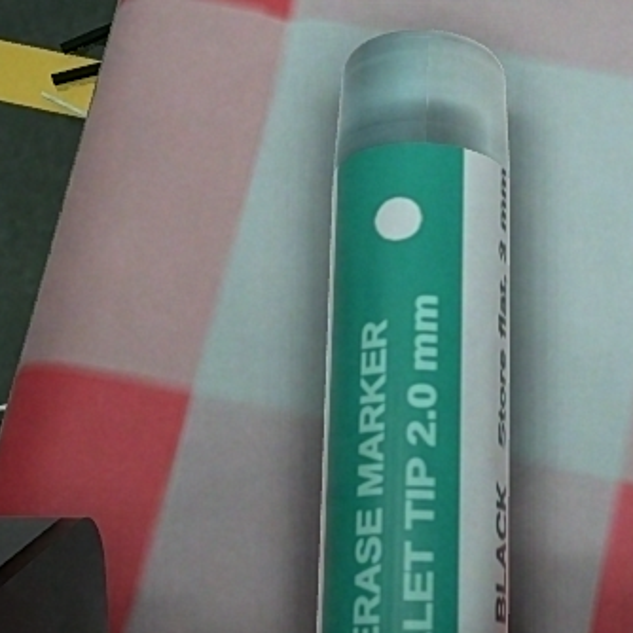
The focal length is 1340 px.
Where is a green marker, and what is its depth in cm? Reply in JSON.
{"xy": [450, 162], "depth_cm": 11.7}
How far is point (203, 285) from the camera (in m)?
0.130
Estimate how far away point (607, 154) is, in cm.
13.3
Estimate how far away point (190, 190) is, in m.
0.133
